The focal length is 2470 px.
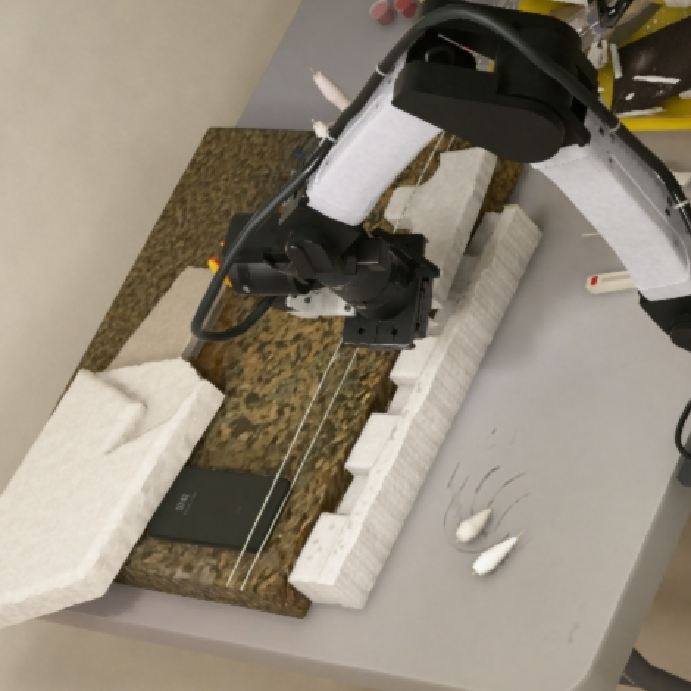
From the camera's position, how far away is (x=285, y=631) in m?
2.217

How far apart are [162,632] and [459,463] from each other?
33.9cm

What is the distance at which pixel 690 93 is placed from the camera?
229.7 cm

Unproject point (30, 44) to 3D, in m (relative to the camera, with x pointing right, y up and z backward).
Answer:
(-0.334, 0.319, -2.612)

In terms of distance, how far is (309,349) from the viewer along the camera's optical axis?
92.20 inches

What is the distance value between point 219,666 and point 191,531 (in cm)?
62.2

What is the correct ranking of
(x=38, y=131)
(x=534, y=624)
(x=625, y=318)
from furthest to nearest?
(x=38, y=131) → (x=625, y=318) → (x=534, y=624)

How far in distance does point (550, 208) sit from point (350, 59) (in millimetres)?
415

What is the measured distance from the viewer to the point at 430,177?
7.816ft

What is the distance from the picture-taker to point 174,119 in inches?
108.88

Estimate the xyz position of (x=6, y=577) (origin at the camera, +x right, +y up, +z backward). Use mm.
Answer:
(-321, -219, -2336)

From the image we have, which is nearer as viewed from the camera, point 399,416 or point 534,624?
point 534,624

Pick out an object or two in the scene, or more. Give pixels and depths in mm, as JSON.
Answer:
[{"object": "black phone", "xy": [218, 521], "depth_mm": 2261}, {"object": "long white foam bar", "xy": [335, 575], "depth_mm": 2151}, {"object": "white foam block", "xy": [68, 510], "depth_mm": 2337}, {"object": "black sandpaper sheet", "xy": [682, 40], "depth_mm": 2343}]

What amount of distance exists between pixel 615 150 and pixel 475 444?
1.477 feet

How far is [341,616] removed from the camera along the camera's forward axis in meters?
2.187

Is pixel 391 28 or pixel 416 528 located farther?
pixel 391 28

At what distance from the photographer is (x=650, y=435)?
6.876ft

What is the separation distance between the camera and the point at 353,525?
2.173m
